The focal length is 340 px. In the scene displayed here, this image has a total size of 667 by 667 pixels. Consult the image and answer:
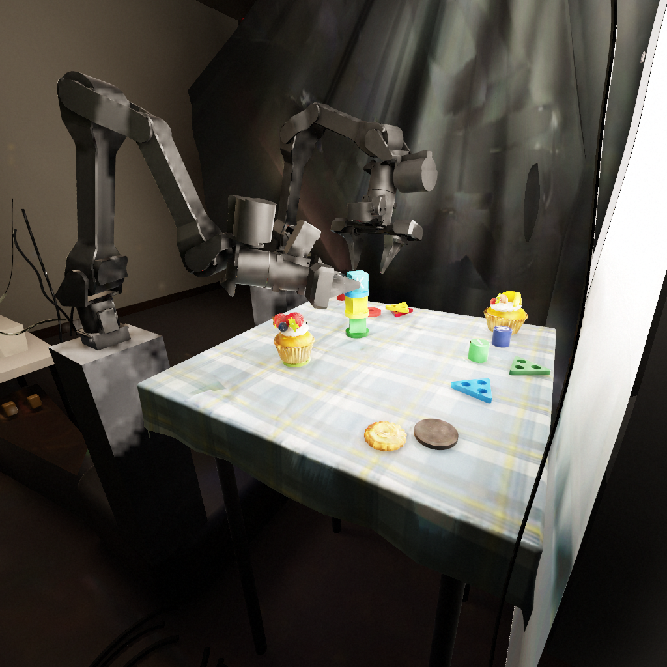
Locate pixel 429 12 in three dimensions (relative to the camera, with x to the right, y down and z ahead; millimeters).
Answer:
(232, -776, 817)

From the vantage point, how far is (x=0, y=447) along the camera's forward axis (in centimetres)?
123.9

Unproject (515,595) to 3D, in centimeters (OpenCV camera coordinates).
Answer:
(14.5, 20.8, 26.8)

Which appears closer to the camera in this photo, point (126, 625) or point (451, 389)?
point (451, 389)

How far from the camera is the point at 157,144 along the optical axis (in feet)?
1.531

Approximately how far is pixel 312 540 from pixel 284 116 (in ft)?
4.588

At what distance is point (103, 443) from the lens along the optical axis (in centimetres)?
63.2

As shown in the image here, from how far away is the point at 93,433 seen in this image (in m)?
0.647

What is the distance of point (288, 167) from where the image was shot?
829mm

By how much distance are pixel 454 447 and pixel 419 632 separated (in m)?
0.780

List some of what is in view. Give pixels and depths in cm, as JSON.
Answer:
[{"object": "dark brown disc", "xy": [434, 438], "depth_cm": 34.8}, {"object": "green cylinder", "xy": [477, 346], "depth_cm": 50.1}, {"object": "blue triangle", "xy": [477, 391], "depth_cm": 41.8}, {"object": "fruit cupcake", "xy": [499, 312], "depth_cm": 59.2}, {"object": "strawberry cupcake", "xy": [294, 329], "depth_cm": 48.6}, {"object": "green triangle", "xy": [518, 362], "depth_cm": 49.1}]

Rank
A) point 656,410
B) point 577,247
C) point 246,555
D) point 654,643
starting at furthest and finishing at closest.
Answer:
point 577,247 > point 246,555 > point 654,643 > point 656,410

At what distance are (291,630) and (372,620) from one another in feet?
0.668

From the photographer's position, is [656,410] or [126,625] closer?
[656,410]

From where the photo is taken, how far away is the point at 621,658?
0.251 metres

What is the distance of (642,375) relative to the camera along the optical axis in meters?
0.544

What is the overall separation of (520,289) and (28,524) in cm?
172.6

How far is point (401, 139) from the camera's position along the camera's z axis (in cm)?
65.0
